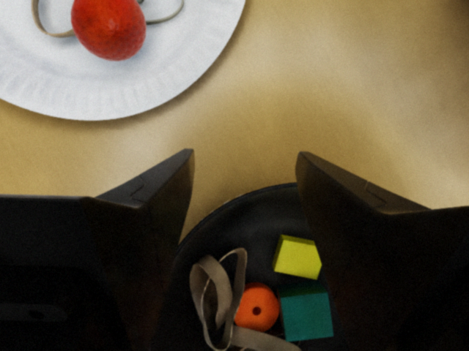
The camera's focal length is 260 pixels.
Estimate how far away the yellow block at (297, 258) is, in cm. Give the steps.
Physical size ≈ 2.8 cm
Opposite edges: (294, 275), (302, 238)
Size in the image = √((302 - 294)² + (275 - 238)²) = 38 px
Depth = focal length · physical size / size in the image = 260 · 2.8 / 38 = 19.2 cm
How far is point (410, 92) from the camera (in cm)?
20.0
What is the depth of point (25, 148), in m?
0.19
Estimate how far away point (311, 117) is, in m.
0.20
